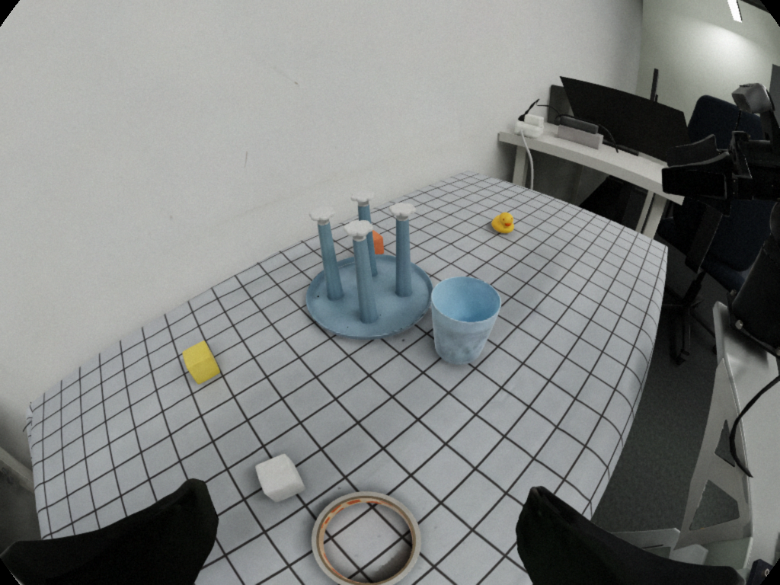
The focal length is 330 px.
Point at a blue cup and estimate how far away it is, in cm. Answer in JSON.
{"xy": [460, 338], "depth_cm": 32.6}
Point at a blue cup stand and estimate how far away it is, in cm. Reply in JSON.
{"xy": [357, 312], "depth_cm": 44.0}
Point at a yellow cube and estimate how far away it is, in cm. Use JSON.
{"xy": [204, 362], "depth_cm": 34.1}
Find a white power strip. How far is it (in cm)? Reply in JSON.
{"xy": [532, 129], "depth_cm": 83.3}
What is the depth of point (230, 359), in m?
0.38
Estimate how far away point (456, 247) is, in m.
0.57
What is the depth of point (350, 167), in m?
0.61
